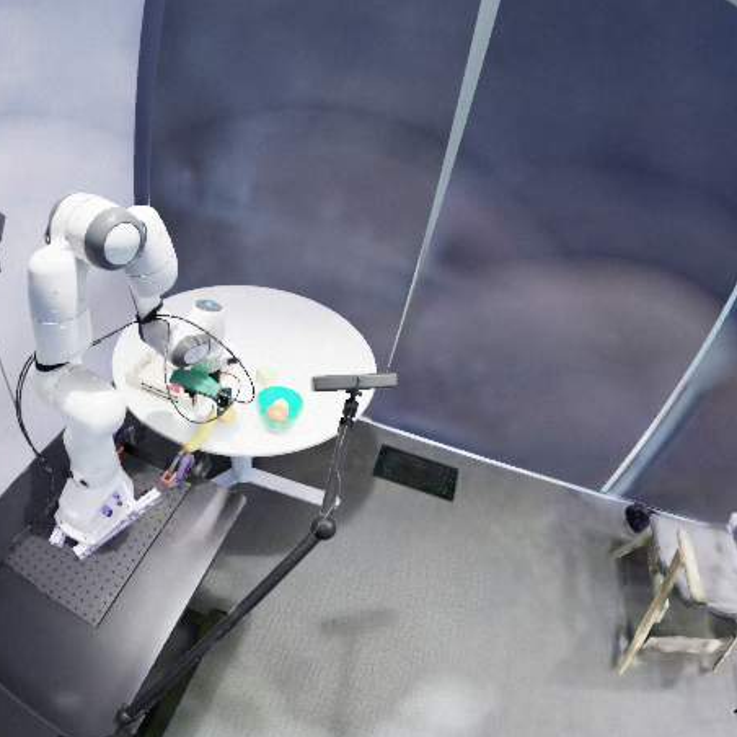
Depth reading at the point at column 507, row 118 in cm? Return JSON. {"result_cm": 152}
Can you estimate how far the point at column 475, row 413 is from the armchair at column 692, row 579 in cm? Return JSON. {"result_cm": 139}
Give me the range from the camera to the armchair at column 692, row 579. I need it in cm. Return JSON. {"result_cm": 140}
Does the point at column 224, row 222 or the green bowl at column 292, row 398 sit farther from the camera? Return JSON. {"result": "point at column 224, row 222"}
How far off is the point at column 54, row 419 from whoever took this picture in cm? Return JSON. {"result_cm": 187}
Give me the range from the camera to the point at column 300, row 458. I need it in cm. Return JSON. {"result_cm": 224}
